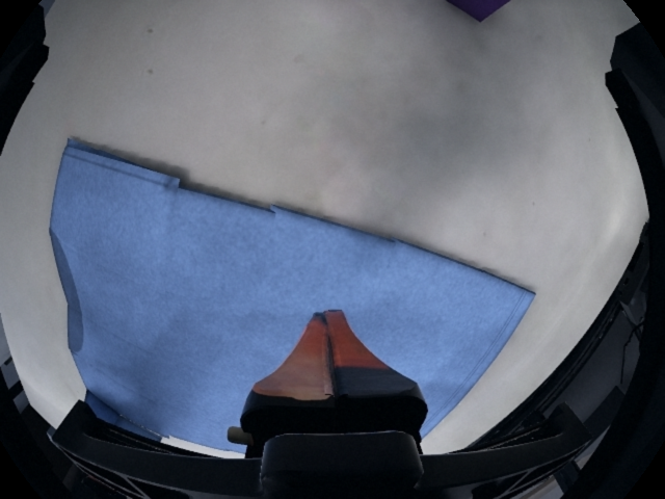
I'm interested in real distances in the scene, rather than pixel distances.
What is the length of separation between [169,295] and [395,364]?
17.3cm

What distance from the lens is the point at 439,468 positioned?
32mm

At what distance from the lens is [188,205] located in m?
0.139

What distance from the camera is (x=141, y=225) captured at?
0.139 meters

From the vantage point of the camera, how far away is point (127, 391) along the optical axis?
0.642 feet

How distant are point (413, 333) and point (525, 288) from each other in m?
0.103

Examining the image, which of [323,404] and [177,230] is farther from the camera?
[177,230]

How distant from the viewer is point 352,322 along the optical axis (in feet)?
0.559

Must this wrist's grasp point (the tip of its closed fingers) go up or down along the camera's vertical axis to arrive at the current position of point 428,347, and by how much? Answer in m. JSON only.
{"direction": "down", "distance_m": 0.038}

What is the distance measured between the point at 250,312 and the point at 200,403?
0.129 m

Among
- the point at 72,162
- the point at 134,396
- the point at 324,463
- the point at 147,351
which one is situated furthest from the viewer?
the point at 134,396

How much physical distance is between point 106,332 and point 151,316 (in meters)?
0.073

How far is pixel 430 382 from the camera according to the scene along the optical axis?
19.5 centimetres

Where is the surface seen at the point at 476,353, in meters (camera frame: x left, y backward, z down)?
(-0.122, -0.189, 0.088)

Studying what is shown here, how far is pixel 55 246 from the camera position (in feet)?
0.460

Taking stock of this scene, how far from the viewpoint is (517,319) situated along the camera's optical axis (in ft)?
0.591

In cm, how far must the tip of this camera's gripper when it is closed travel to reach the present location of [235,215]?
7.9

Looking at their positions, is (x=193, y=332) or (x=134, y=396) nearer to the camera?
(x=193, y=332)

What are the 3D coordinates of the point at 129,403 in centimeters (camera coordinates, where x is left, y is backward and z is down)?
(23.4, -20.3, 17.7)

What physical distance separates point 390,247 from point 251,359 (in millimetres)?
127

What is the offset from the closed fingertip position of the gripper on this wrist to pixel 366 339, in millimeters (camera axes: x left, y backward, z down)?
(-27, -53, 26)

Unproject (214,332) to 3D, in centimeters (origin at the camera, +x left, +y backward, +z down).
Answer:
(8.4, -17.0, 5.9)

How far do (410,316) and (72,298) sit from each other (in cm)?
29.8

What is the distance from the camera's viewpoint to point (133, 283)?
0.154 m

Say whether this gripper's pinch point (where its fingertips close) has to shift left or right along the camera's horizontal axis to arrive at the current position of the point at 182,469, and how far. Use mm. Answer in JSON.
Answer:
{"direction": "left", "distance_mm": 24}

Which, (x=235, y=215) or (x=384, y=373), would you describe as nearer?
(x=384, y=373)

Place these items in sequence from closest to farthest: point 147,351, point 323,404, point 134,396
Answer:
1. point 323,404
2. point 147,351
3. point 134,396
